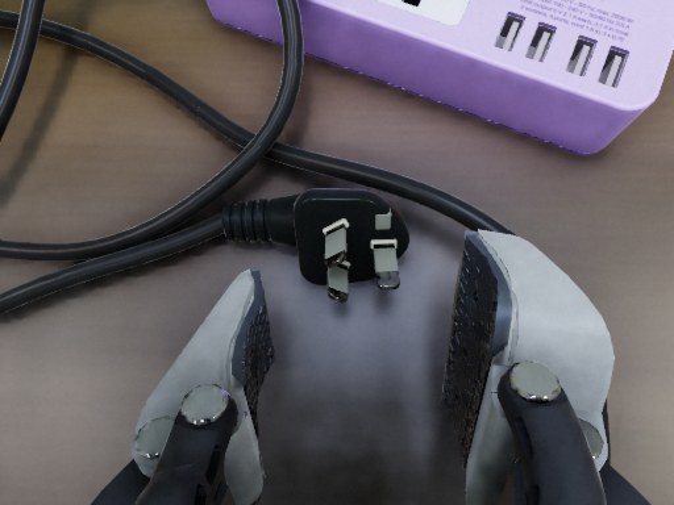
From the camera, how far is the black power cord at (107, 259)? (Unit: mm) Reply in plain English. From the lens, the black power cord at (107, 259) is about 156 mm away.
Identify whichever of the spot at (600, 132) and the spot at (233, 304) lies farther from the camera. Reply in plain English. Of the spot at (600, 132) and the spot at (233, 304), the more remote from the camera is the spot at (600, 132).
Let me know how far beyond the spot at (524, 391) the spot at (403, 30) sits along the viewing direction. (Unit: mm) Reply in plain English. The range offset of the spot at (403, 30) beyond the spot at (524, 391) is 75 mm.
